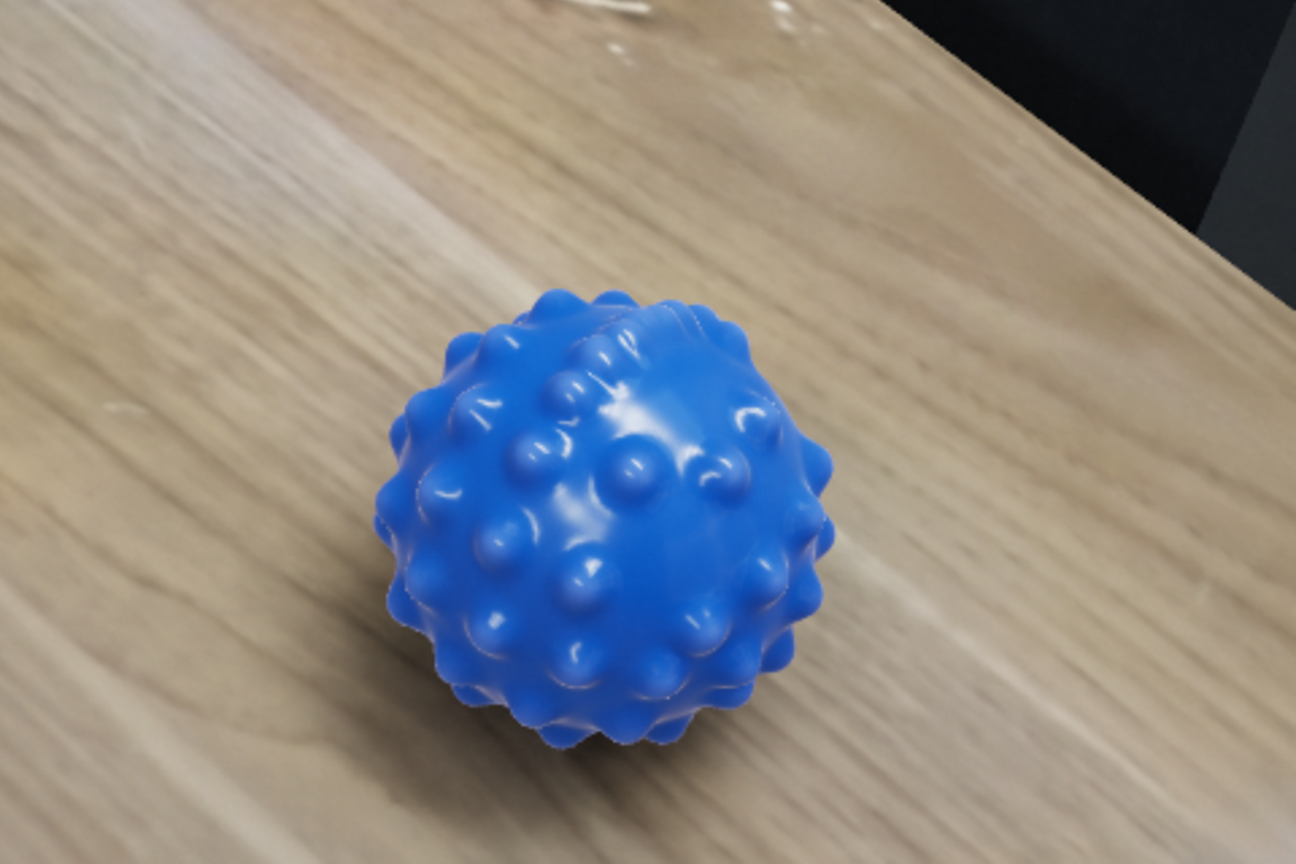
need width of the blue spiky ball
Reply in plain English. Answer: The breadth of the blue spiky ball is about 56 millimeters.
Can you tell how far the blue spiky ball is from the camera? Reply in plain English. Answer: In camera coordinates, the blue spiky ball has a depth of 743 millimeters.
